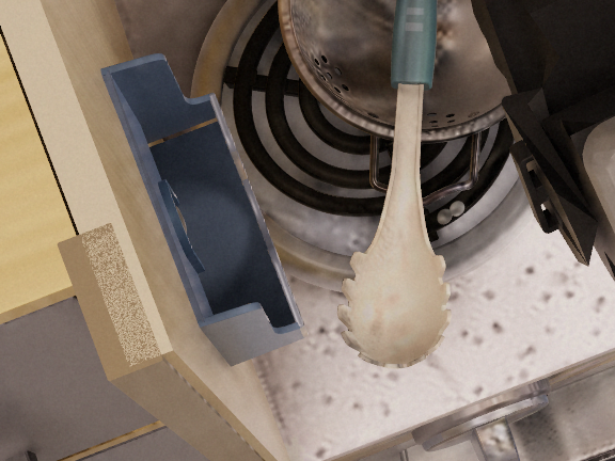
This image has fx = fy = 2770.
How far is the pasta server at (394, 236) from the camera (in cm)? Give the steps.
Physical size ≈ 12.3 cm
Opposite edges: (394, 14), (394, 368)
Size in the image = 368 - 14 = 354 px
Depth = focal length * physical size / size in the image = 2770 * 12.3 / 354 = 96.2 cm
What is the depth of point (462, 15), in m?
0.981
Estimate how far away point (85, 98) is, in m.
0.576
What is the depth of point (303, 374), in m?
0.988
